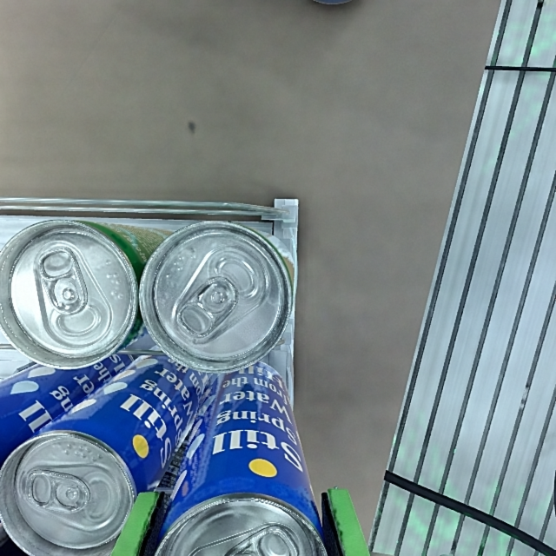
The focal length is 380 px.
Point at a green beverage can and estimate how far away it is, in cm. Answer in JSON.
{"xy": [191, 289], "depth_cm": 13.4}
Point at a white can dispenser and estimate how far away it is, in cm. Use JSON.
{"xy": [287, 217], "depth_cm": 22.5}
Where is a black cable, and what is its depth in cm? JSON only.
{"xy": [468, 509], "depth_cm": 37.4}
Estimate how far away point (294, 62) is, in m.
0.26
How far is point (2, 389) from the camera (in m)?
0.17
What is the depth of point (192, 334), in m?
0.13
